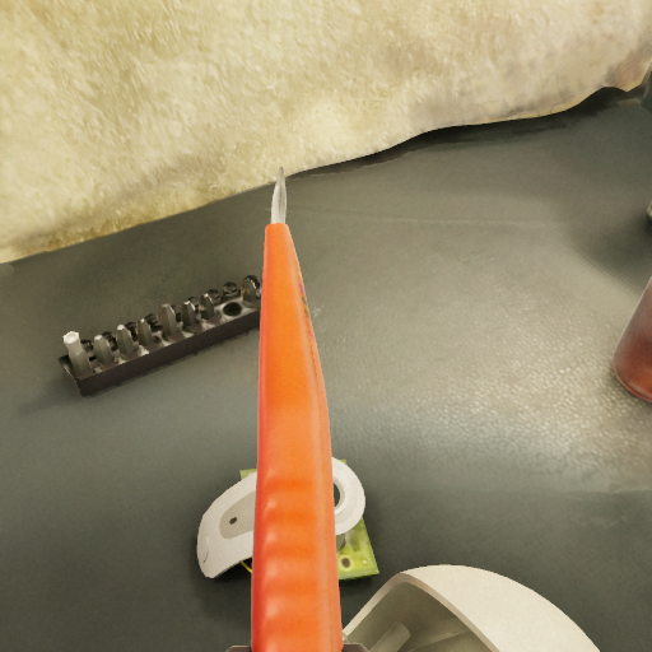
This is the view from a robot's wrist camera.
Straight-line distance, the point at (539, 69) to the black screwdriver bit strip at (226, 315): 18.8cm.
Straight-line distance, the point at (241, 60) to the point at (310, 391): 25.3cm.
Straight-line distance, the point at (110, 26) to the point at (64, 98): 3.5cm.
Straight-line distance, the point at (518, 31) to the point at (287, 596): 29.5cm.
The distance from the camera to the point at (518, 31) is 32.4cm.
